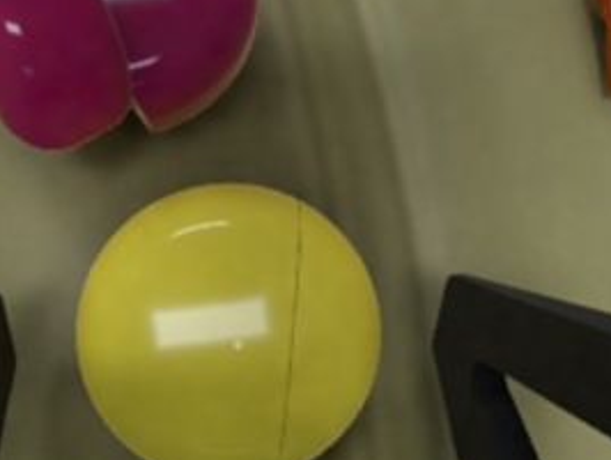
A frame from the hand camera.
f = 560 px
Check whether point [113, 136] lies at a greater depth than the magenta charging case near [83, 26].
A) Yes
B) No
A) Yes
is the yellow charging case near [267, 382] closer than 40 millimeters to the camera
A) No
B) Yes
A) No
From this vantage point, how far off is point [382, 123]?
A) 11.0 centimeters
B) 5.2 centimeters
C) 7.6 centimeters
A) 11.0 centimeters
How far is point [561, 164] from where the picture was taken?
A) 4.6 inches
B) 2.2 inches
A) 4.6 inches
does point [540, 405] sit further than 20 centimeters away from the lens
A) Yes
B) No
B) No
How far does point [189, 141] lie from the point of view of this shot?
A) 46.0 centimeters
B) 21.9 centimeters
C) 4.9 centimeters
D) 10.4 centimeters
D) 10.4 centimeters
